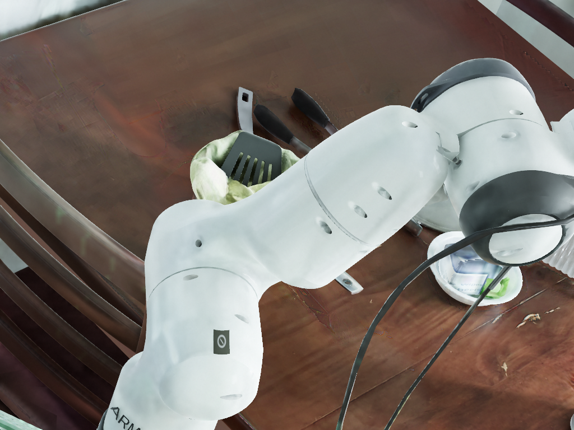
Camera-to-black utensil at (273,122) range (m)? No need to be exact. 2.8 metres.
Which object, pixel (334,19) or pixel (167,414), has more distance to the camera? Pixel (334,19).
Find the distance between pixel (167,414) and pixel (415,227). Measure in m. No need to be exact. 0.9 metres.
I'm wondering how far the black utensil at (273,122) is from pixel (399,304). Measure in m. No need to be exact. 0.3 metres.
